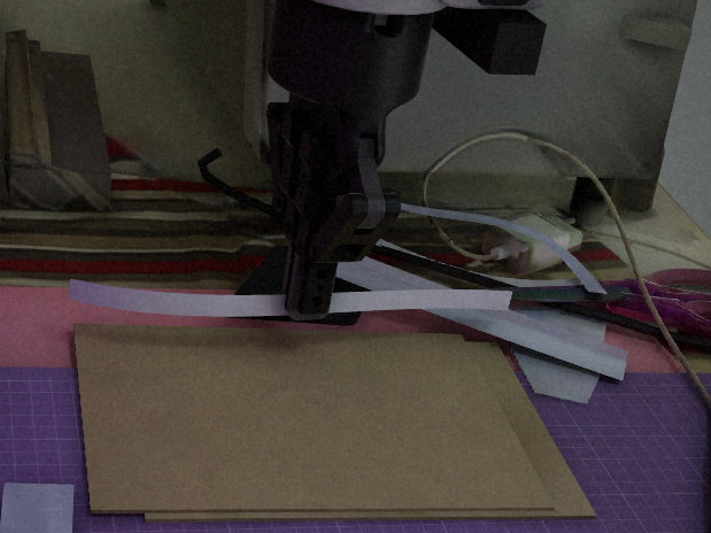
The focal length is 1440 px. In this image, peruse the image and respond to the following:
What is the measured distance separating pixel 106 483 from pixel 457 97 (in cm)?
36.4

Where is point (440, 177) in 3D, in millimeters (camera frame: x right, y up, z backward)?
(61, 64, -1038)

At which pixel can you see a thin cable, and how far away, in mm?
(675, 350), 830 mm

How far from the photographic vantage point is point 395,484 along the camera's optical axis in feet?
2.219

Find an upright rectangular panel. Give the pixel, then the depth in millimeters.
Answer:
(18, 105), 945 millimeters

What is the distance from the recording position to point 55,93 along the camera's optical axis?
997 millimetres

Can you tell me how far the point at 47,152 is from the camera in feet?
2.930

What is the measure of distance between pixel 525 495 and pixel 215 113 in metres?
0.490

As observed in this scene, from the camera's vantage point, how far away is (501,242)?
91.5cm

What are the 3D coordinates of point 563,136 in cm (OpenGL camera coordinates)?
(13.4, 8.4, -92.7)

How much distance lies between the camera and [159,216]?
0.906 meters

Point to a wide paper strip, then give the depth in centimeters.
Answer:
[563, 344], 81.8 centimeters

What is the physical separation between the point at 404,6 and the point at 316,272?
152mm

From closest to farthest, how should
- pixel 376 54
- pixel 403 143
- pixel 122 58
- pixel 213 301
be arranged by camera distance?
pixel 376 54 < pixel 213 301 < pixel 403 143 < pixel 122 58

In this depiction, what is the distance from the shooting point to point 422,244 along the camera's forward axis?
0.932m

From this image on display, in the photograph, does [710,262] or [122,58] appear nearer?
[710,262]

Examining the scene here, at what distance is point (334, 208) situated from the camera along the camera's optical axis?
2.313 feet

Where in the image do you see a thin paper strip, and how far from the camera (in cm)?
[177,302], 72.7 cm

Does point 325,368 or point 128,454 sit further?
point 325,368

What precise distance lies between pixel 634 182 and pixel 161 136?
339 millimetres

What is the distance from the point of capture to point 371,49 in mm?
647
